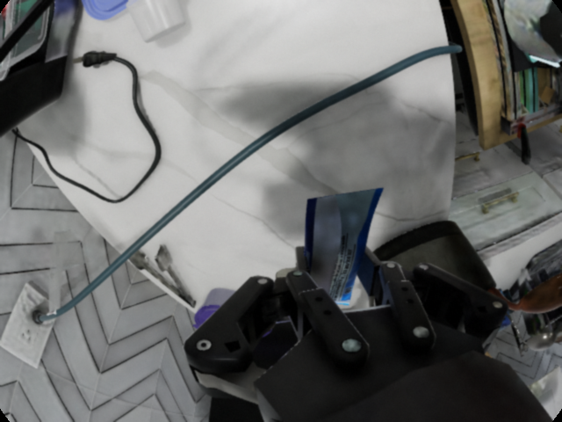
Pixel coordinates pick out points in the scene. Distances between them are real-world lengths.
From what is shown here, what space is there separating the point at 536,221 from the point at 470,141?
0.461 meters

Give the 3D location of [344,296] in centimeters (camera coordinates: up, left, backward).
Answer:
(-6.9, -5.1, -17.8)

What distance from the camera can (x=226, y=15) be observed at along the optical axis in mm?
167

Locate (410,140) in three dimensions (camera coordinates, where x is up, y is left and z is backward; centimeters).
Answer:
(8.5, -15.6, -24.7)

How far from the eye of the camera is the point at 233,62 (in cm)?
20.1

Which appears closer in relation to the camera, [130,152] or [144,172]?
[130,152]

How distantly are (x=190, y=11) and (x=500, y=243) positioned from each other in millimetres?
746

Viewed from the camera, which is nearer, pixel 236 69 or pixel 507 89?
pixel 236 69

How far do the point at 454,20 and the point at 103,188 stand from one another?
75.3cm

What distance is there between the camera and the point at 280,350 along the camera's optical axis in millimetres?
503

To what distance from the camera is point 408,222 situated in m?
0.338

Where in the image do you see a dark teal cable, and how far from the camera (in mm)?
(355,87), 178 mm

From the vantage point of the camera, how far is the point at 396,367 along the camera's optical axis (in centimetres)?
5.6

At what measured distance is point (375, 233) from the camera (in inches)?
13.99

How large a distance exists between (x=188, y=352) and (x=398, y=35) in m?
0.285

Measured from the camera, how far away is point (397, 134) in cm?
24.4

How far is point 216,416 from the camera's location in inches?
16.24

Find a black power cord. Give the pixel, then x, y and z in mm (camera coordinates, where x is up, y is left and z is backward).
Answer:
(90, 61), at (167, 213, -165)
